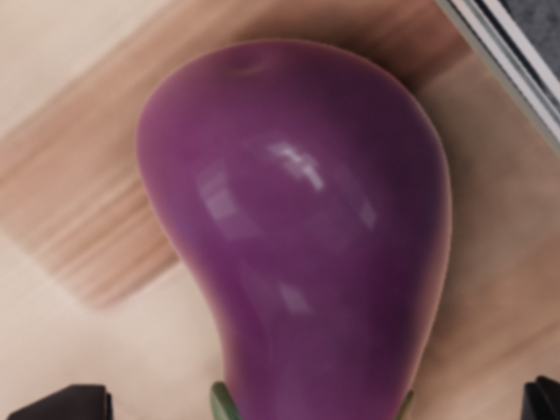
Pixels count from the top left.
How long would a straight line from the spot at x=184, y=334 to the purple eggplant seen at x=312, y=351 be? Report lengths in centimetres. A rough figure will do. Number only.
Answer: 3
What distance separates the purple eggplant seen at x=312, y=351 from the camera? Report lengths in centimetres. A rough figure will do. Number only.
Answer: 14
Check whether the distance from the camera to the spot at x=358, y=177 is below 20 centimetres. Return a boolean.
Answer: True
the spot at x=543, y=405 vs the spot at x=141, y=342, which is further away
Answer: spot at x=141, y=342
From where this photo was taken, how far away is the spot at x=184, y=334? Report lengths in centimetres. A rough figure will do. Number only.
Answer: 17
What's the range from the camera to the spot at x=193, y=287? Report lengths in centimetres. A rough figure will do. Number only.
Answer: 17
What depth would a depth sensor at the camera report for the spot at x=32, y=372? Report lengths in centimetres. A rough figure will do. Number only.
Answer: 17
I want to know how far the spot at x=505, y=132 is from the camera. Report lengths in centimetres. A rough figure will do. Number only.
Answer: 15
